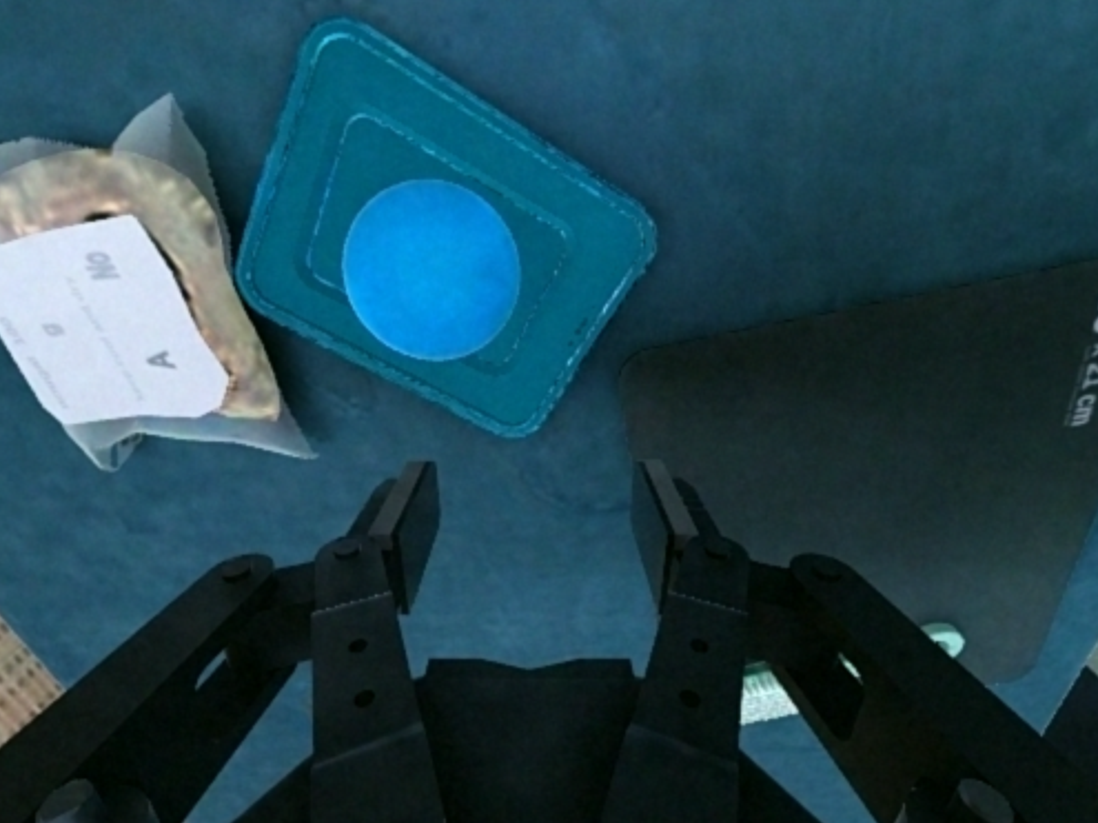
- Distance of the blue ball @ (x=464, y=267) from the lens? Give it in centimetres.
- 15.8 centimetres
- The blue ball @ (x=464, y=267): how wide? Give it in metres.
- 0.058 metres
